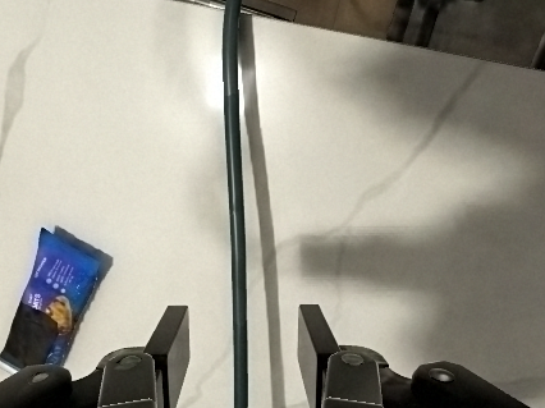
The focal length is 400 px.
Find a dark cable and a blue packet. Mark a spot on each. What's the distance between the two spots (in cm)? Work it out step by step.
Dark cable: at (238, 225), depth ≈ 20.9 cm
Blue packet: at (67, 288), depth ≈ 27.9 cm
Gap across the image ≈ 12.9 cm
Depth gap = 27.9 - 20.9 = 7.0 cm
Straight-line distance = √(gap across the image² + depth gap²) = √(12.9² + 7.0²) = 14.7 cm
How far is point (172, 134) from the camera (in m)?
0.239
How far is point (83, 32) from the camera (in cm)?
23.2
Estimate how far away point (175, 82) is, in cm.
22.9
